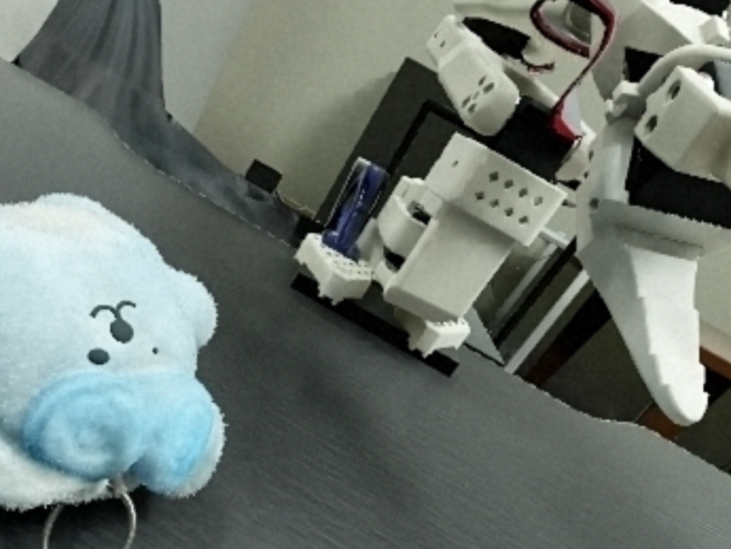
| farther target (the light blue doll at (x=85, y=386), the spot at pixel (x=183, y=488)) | The spot at pixel (x=183, y=488) |
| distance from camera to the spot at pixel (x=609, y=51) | 24cm |
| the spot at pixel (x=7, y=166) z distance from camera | 27cm |
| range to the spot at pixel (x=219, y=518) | 15cm |
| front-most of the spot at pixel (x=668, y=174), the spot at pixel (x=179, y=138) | The spot at pixel (x=668, y=174) |
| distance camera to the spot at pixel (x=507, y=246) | 31cm |
